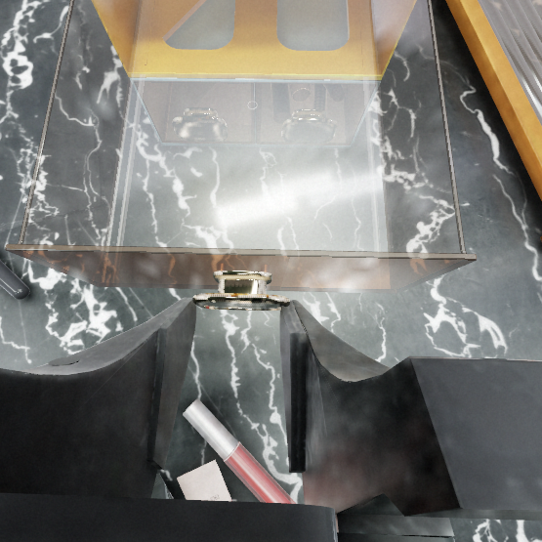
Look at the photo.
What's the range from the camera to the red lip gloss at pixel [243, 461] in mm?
~215 millimetres
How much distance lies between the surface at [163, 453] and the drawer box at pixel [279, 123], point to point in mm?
~177 millimetres
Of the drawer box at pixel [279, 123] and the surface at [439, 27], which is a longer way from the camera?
the surface at [439, 27]
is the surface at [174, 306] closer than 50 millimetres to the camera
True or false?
false
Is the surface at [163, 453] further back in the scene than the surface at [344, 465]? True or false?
true
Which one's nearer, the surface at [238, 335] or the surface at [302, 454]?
the surface at [302, 454]
